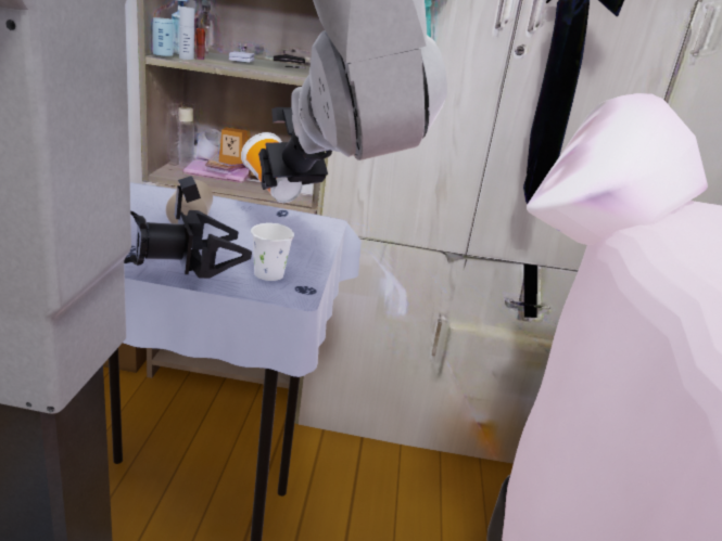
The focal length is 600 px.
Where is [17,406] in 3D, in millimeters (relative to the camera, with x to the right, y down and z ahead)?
(-350, 138, 611)

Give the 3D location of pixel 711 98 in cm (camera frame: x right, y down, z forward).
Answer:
(77.3, -38.1, 132.7)

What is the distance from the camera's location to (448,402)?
1745mm

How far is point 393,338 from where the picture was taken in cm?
167.7

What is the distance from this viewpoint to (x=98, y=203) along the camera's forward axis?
1.945 feet

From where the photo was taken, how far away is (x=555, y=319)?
1595 mm

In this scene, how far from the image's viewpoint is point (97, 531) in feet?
2.679

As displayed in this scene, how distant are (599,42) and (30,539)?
1.361 meters

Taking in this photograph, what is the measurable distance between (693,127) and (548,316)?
1.844 ft

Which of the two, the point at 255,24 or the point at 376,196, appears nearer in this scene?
the point at 376,196

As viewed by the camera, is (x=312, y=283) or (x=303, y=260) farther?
(x=303, y=260)

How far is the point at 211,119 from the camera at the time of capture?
5.981 feet

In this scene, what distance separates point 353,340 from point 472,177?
0.568 m

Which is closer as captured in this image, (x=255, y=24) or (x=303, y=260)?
(x=303, y=260)

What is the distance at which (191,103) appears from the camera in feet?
5.931

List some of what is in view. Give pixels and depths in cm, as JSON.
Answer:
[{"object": "light blue container", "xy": [161, 39], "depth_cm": 148.4}, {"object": "white spray bottle", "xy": [185, 29], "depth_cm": 150.6}, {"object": "clear bottle", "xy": [186, 133], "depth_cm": 171.3}, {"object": "white paper cup", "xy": [273, 236], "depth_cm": 104.0}]

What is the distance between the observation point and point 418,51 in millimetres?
458

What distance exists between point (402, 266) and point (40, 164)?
1.152 meters
